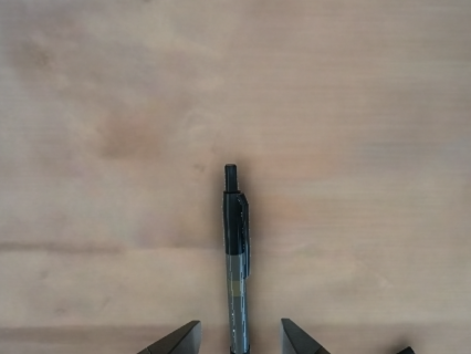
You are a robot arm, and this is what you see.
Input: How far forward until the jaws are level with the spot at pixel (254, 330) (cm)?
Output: 1.9 centimeters
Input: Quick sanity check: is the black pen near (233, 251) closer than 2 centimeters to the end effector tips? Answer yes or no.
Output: no
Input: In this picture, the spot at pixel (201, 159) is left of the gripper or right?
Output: left
